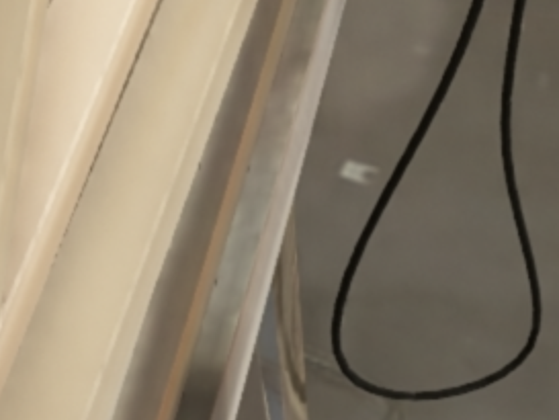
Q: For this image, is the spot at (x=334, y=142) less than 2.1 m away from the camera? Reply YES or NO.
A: YES
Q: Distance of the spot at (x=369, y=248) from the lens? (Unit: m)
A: 1.510 m
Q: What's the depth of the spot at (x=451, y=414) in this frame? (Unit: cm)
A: 139.8 cm
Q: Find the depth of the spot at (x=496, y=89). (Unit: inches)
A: 64.3 in
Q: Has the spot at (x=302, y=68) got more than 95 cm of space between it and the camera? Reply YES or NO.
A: NO
